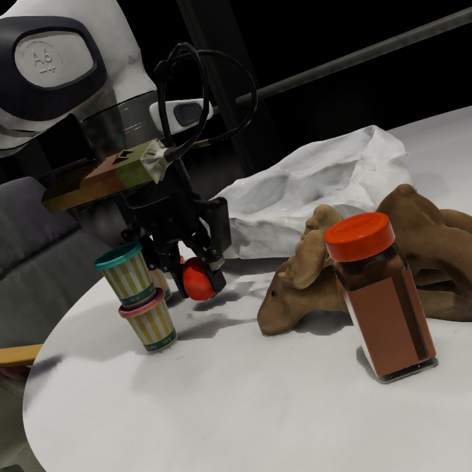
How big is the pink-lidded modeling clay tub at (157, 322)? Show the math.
Real size ≈ 3.9 cm
Endpoints: (138, 337), (172, 320)
Size in the image = √((172 − 138)² + (337 − 320)²) = 38 px
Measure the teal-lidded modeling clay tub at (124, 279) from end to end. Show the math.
Real size ≈ 3.9 cm
Endpoints: (113, 290), (149, 273)
Size in the image = √((149 − 113)² + (290 − 273)²) = 40 px
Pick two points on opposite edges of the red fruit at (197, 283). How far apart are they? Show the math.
Real size ≈ 5.0 cm
Endpoints: (185, 261), (206, 299)
Size in the image = √((206 − 185)² + (299 − 261)²) = 43 px
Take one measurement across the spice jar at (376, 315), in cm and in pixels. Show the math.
Real size ≈ 4.9 cm
Endpoints: (353, 324), (419, 300)
Size in the image = √((419 − 353)² + (324 − 300)²) = 70 px
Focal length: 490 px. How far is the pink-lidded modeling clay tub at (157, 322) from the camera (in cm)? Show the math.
Distance = focal length × real size ÷ size in the image = 490 × 3.9 ÷ 38 = 50.3 cm
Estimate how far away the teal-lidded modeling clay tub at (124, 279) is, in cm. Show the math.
Distance = focal length × real size ÷ size in the image = 490 × 3.9 ÷ 40 = 47.8 cm
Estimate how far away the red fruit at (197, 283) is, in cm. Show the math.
Distance = focal length × real size ÷ size in the image = 490 × 5.0 ÷ 43 = 57.0 cm
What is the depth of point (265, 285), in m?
0.568
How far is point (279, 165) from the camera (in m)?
0.772
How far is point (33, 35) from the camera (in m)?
0.401
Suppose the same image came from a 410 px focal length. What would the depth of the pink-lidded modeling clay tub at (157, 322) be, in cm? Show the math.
Distance = focal length × real size ÷ size in the image = 410 × 3.9 ÷ 38 = 42.1 cm
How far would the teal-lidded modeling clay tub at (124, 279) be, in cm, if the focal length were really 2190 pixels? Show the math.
Distance = focal length × real size ÷ size in the image = 2190 × 3.9 ÷ 40 = 213.5 cm
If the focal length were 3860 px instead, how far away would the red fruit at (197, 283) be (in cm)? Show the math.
Distance = focal length × real size ÷ size in the image = 3860 × 5.0 ÷ 43 = 448.8 cm
